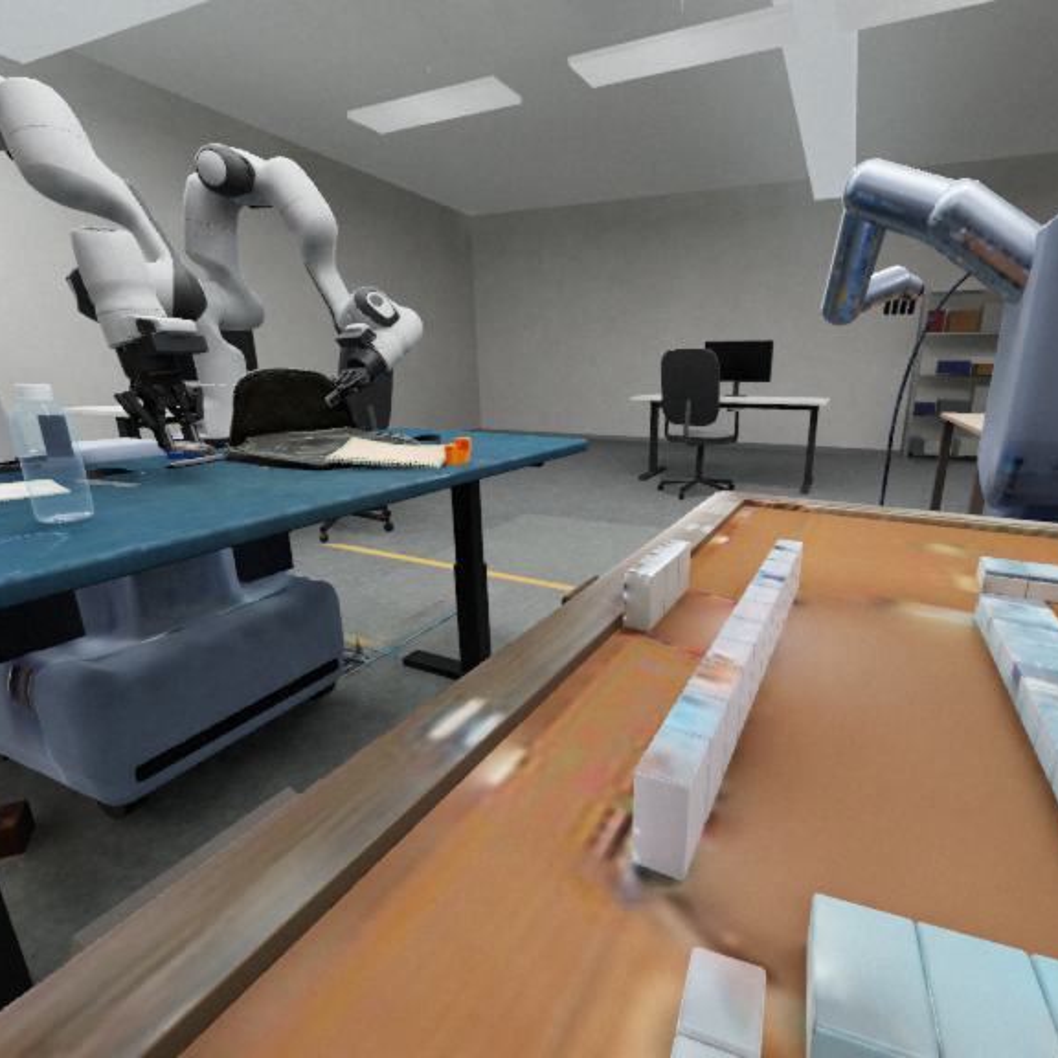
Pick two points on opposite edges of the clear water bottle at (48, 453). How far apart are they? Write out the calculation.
Actual span ≈ 14.4 cm
Edge pixels: (35, 400), (65, 521)
Span in pixels = √((65 - 35)² + (521 - 400)²) = 125 px
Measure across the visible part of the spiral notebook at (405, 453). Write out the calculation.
Actual span ≈ 20.2 cm
Edge pixels: (339, 449), (444, 456)
Span in pixels = √((444 - 339)² + (456 - 449)²) = 105 px
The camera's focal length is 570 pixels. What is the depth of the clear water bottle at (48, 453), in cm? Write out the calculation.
Depth = focal length · actual span / span in pixels = 570 · 14.4 / 125 = 65.7 cm
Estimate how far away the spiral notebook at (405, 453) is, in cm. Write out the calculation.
Depth = focal length · actual span / span in pixels = 570 · 20.2 / 105 = 109.7 cm
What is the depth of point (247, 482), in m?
0.958
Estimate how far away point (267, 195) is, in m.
1.315
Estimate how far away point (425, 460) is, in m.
1.116
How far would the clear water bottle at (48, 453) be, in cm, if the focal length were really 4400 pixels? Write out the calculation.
Depth = focal length · actual span / span in pixels = 4400 · 14.4 / 125 = 506.9 cm
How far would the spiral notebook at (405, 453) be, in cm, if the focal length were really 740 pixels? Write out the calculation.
Depth = focal length · actual span / span in pixels = 740 · 20.2 / 105 = 142.4 cm
